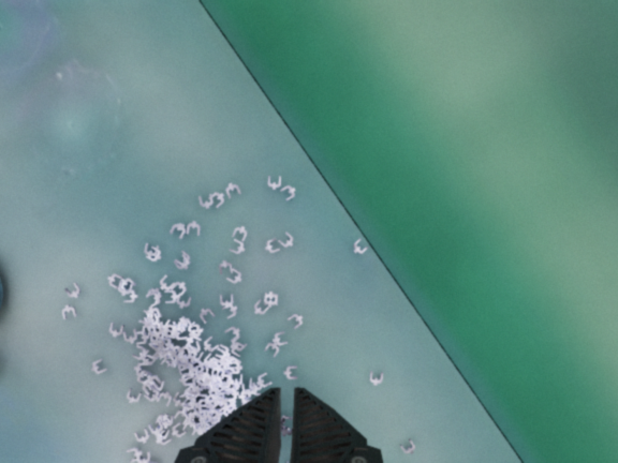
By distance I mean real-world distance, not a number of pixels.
**Let me check the distance from point (x=525, y=144) to point (x=475, y=113).**
3.1 cm

**Give me the range from the camera to point (x=167, y=253).**
18.9 cm

**Is point (x=309, y=235) nearer than 40 cm to the camera or not? Yes or no?**
Yes

**Camera distance of point (x=525, y=144)?**
19.0 cm

**Let me know the depth of point (x=327, y=66).**
18.8 cm

